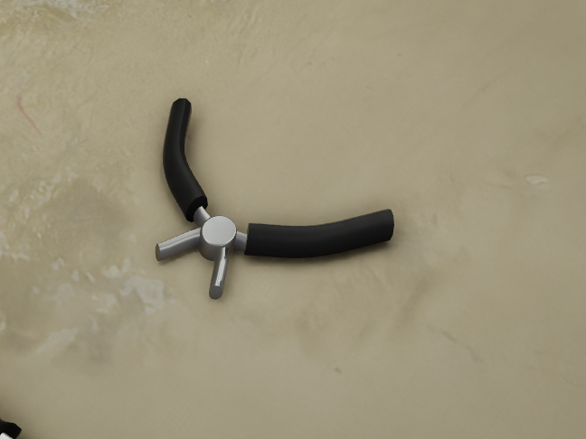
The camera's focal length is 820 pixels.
[INFO] measured depth of pixel (247, 416): 11.7 inches.
[INFO] pixel (517, 270) depth from viewpoint: 13.0 inches.
[INFO] pixel (460, 97) depth estimate: 15.1 inches.
[INFO] distance camera to pixel (196, 284): 12.9 inches.
[INFO] viewer distance to pixel (486, 23): 16.2 inches.
[INFO] depth at pixel (466, 191): 13.9 inches.
